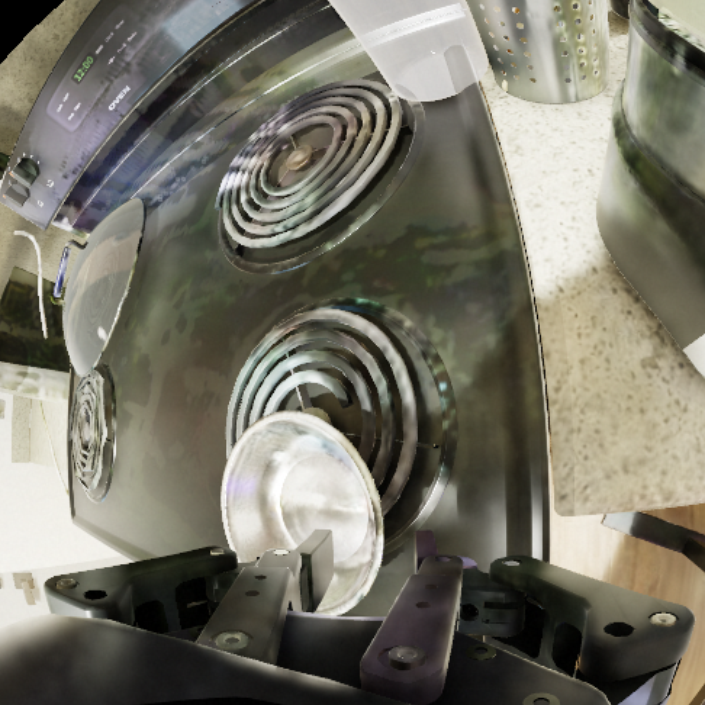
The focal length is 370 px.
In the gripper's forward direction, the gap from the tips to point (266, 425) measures 4.8 centimeters.
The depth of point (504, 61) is 20.4 centimeters.
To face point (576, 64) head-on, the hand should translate 15.1 centimeters right and 33.9 centimeters up.
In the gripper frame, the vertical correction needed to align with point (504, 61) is 35.8 centimeters up.
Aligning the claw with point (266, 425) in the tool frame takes 6.5 centimeters left and 5.5 centimeters up.
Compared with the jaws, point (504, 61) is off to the right.
